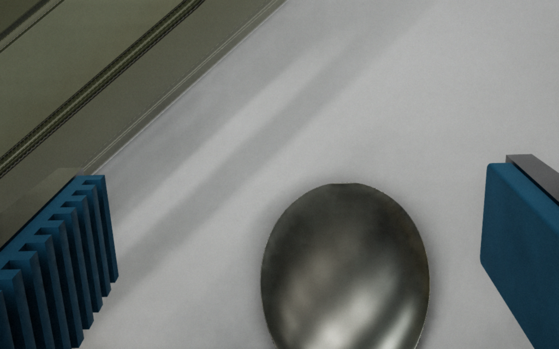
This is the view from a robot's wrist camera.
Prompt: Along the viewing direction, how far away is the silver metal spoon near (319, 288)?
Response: It's roughly 141 millimetres from the lens.

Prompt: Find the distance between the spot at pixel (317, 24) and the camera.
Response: Estimated at 165 millimetres.

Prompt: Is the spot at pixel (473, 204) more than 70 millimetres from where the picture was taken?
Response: yep

